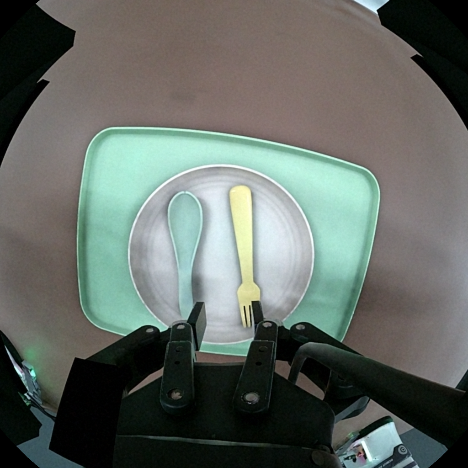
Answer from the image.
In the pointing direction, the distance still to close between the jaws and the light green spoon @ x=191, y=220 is 71 millimetres.
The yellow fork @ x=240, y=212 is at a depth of 213 millimetres.
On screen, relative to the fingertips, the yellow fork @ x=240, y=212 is higher.
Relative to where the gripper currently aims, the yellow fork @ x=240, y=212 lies 10 millimetres right and 76 millimetres up.
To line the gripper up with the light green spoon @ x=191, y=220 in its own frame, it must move 68 millimetres up.
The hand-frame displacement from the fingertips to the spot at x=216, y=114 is 17 millimetres left, 193 millimetres up and 87 millimetres forward.
